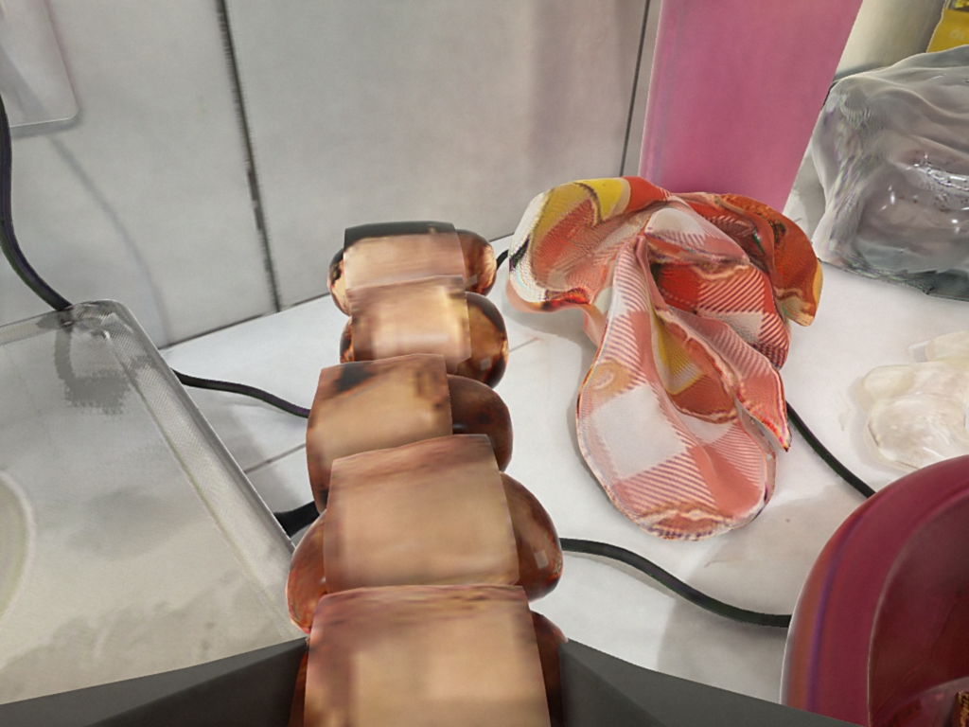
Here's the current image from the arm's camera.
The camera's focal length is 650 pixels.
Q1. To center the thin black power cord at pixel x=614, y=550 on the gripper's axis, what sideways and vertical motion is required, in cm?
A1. 6.1 to the right, then 3.8 down

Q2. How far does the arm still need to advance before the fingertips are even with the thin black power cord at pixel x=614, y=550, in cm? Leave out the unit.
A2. 15.8

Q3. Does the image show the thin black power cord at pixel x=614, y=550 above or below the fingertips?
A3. above

